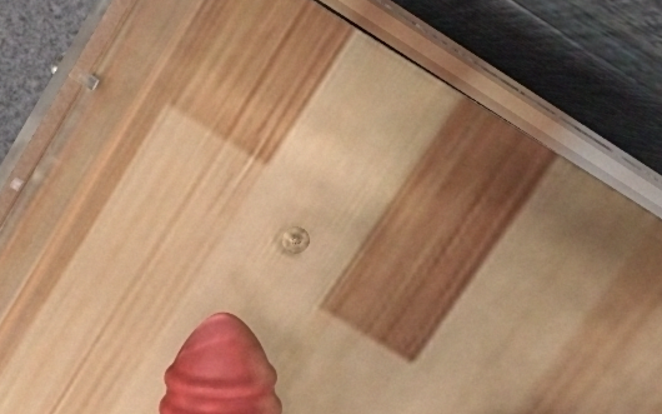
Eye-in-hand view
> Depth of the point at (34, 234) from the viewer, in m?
Approx. 0.145 metres.
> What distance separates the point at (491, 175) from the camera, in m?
Approx. 0.162 metres.
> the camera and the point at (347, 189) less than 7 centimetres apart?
No.
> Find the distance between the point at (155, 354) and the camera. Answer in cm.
Approx. 15.9 centimetres.
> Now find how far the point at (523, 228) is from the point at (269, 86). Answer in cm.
Approx. 7.5 centimetres.
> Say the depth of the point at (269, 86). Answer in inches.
Approx. 5.8 inches.
